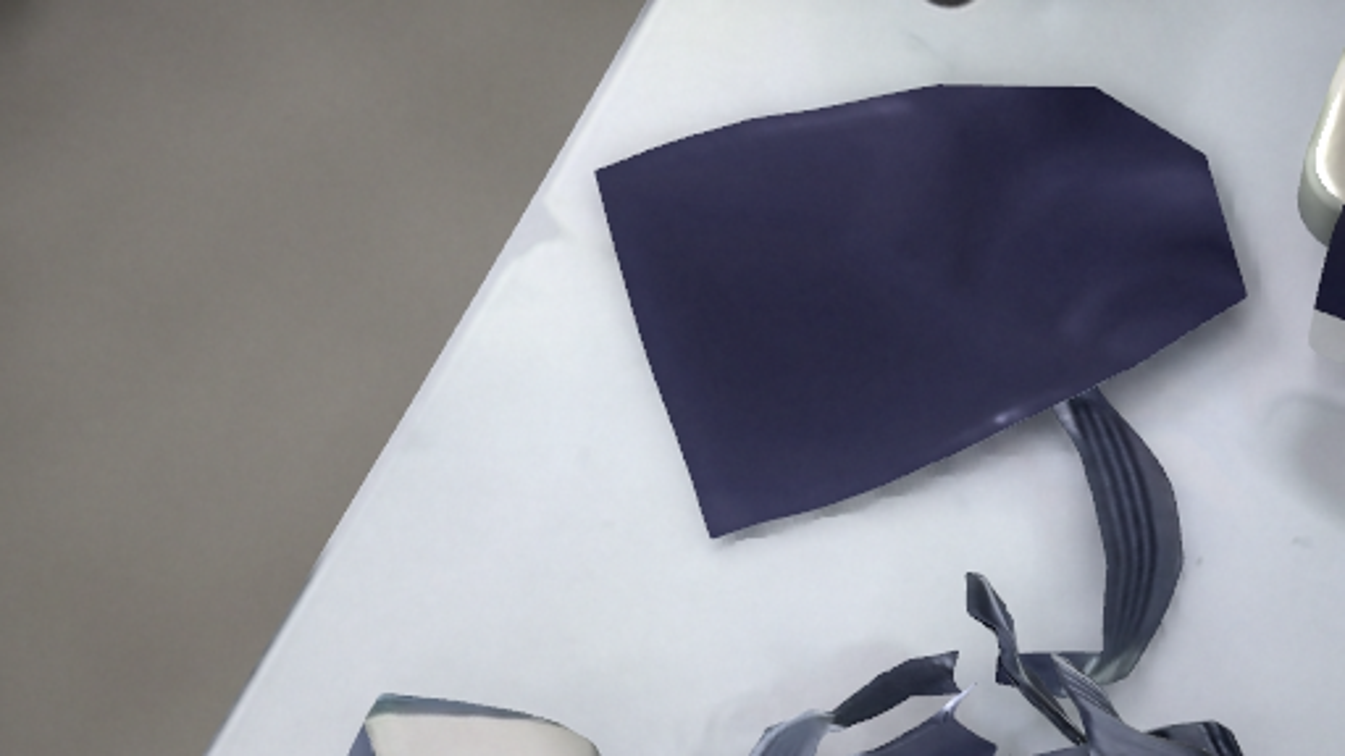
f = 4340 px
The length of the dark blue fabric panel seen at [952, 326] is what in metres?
0.18

